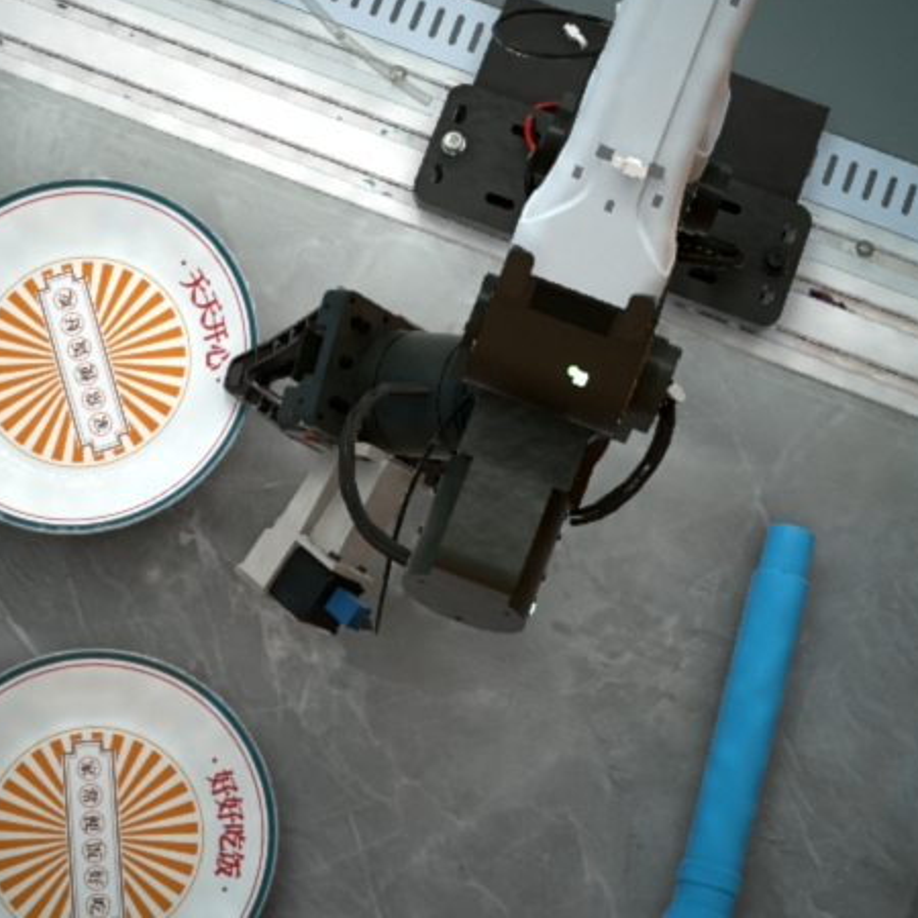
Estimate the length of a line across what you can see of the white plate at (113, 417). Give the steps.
Physical size ≈ 17.7 cm
Opposite edges: (44, 531), (107, 177)
Apparent size = √((107 − 44)² + (531 − 177)²) = 360 px
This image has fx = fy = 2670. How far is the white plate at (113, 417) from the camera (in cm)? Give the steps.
Depth = focal length × physical size ÷ apparent size = 2670 × 17.7 ÷ 360 = 131.3 cm
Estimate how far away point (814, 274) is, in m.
1.387
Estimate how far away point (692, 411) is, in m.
1.363
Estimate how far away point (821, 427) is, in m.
1.364
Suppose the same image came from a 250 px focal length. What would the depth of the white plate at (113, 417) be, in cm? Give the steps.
Depth = focal length × physical size ÷ apparent size = 250 × 17.7 ÷ 360 = 12.3 cm
